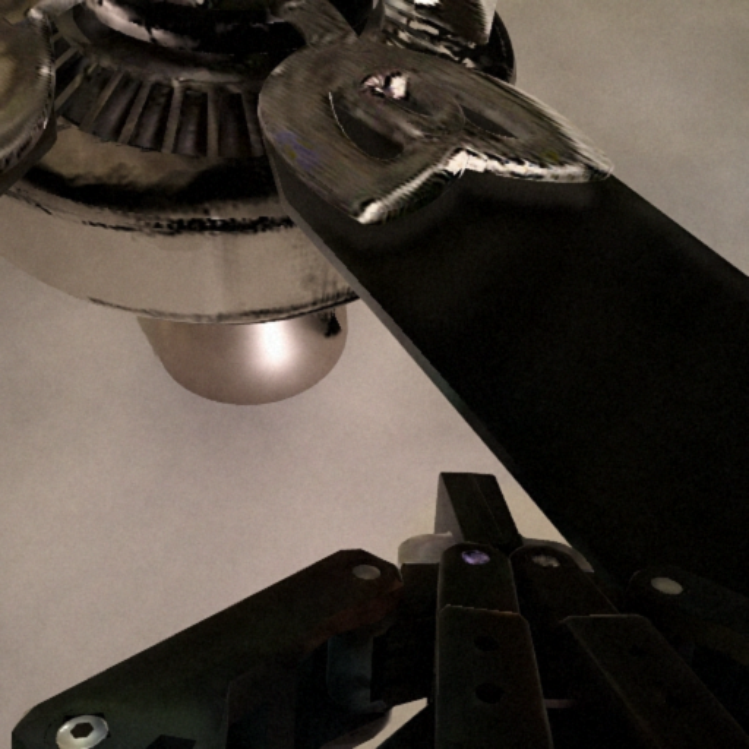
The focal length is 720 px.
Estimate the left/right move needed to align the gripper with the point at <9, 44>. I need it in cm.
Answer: 15.1 cm left
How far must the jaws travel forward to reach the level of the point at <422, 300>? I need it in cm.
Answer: Roughly 4.0 cm
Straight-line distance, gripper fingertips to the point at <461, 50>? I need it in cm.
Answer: Roughly 27.0 cm
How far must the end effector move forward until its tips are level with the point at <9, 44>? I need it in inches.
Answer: Roughly 5.3 in
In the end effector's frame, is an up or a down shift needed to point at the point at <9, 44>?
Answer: Up
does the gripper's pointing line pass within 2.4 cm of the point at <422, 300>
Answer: Nope
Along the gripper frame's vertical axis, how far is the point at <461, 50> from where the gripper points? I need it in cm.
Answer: 13.6 cm up
